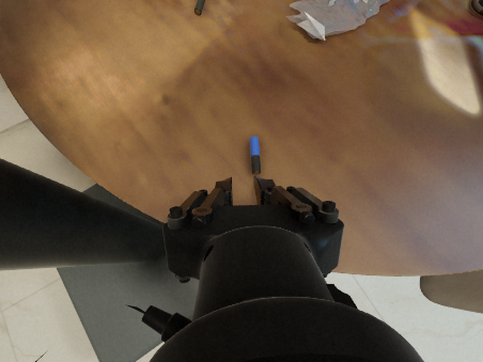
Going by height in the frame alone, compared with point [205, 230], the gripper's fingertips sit higher.
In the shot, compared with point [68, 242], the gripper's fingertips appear higher.
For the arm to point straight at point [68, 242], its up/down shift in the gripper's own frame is 113 mm down.
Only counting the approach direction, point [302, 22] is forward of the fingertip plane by 156 mm.
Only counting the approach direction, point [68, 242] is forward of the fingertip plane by 70 mm.
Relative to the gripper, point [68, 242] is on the left.
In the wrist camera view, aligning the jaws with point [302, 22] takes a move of 86 mm to the right and 172 mm up.
